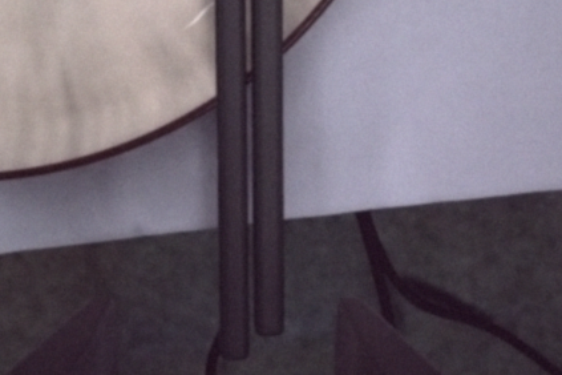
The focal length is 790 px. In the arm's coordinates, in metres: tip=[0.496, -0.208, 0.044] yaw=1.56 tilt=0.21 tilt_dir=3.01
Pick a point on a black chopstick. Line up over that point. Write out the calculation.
Black chopstick: pixel (230, 289)
Going straight down, the gripper lands at: (221, 232)
Gap right in the image: about 0.002 m
Gap up in the image: about -0.012 m
Image right, in the arm's axes = (cos(yaw), sin(yaw)) = (cos(1.56), sin(1.56)) = (0.011, 1.000)
Image up, in the arm's axes = (-sin(yaw), cos(yaw)) = (-1.000, 0.011)
Move = gap right * image right + gap up * image up = 0.002 * (0.011, 1.000) + (-0.012) * (-1.000, 0.011) = (0.012, 0.002) m
New position = tip + move = (0.496, -0.208) + (0.012, 0.002) = (0.508, -0.206) m
Distance to move = sqrt(0.012^2 + 0.002^2) = 0.012 m
Already lined up (within 0.02 m)? 0.012 < 0.02, so yes
